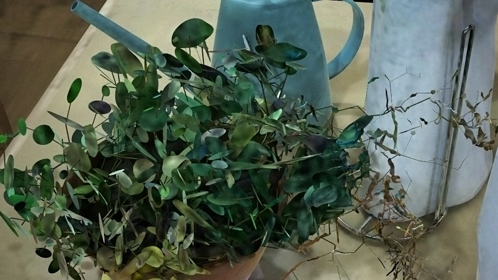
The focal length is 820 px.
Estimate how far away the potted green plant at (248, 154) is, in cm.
73.6
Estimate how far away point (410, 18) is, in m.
0.683
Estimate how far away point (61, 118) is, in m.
0.779
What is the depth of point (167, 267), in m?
0.686
